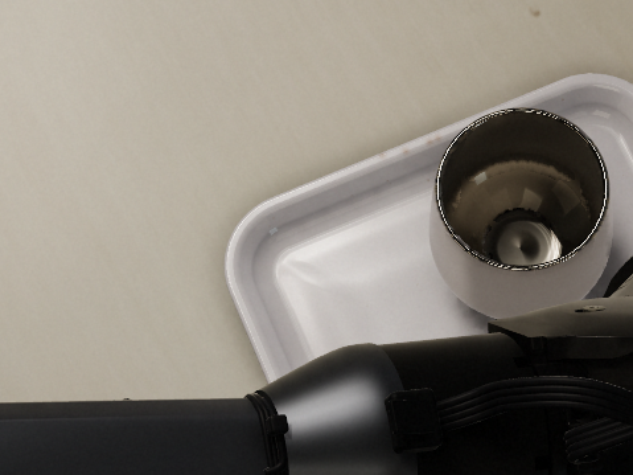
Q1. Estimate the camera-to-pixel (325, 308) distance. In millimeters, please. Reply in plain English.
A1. The depth of pixel (325, 308) is 1161 millimeters.

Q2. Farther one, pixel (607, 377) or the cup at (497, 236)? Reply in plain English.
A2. Of pixel (607, 377) and the cup at (497, 236), the one with the larger depth is the cup at (497, 236).

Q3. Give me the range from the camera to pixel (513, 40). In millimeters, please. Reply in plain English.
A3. The camera sees pixel (513, 40) at a depth of 1200 millimeters.

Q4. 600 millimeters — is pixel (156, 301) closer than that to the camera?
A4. no

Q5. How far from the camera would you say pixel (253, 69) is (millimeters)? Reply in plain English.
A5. Measured from the camera, pixel (253, 69) is 1202 millimeters away.

